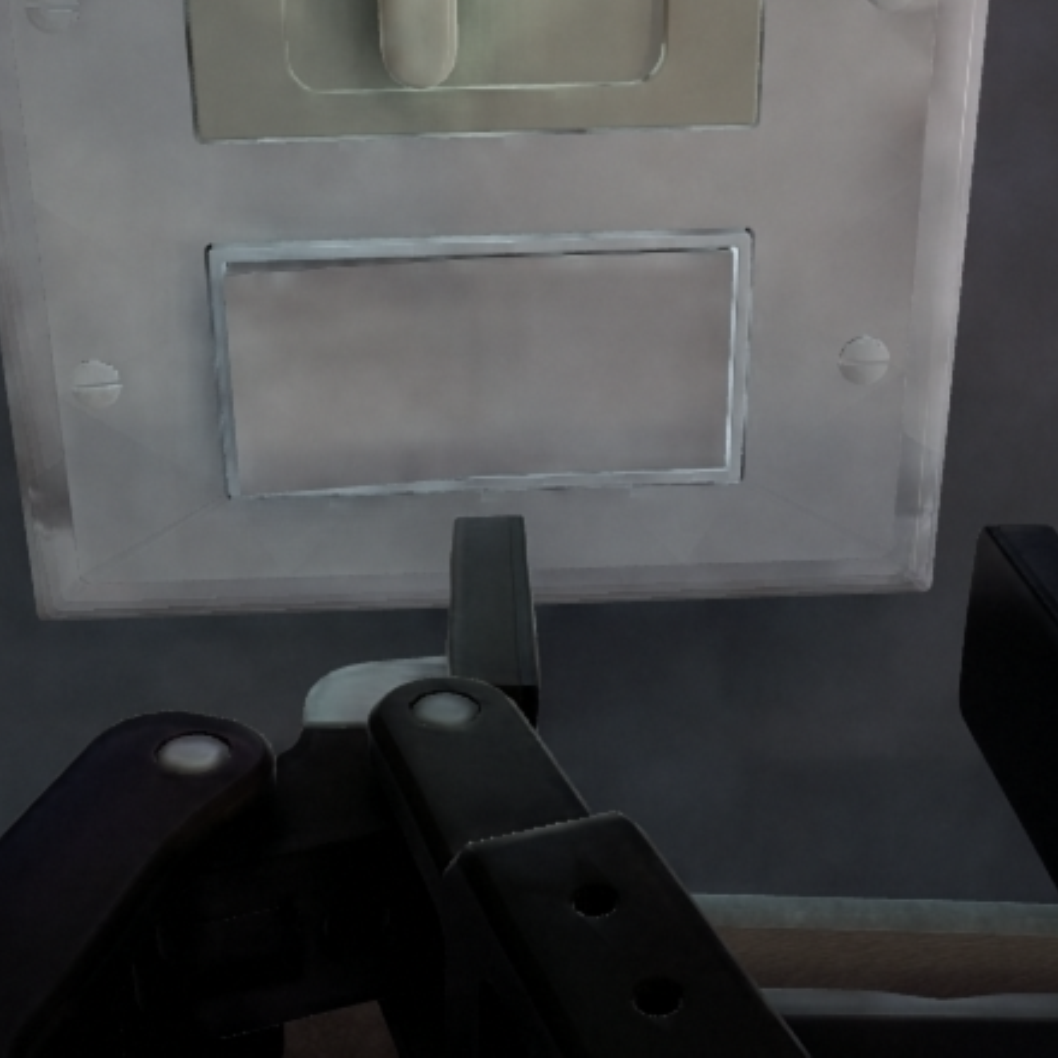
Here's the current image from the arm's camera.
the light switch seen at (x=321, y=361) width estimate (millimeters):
29
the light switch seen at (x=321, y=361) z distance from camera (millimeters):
203
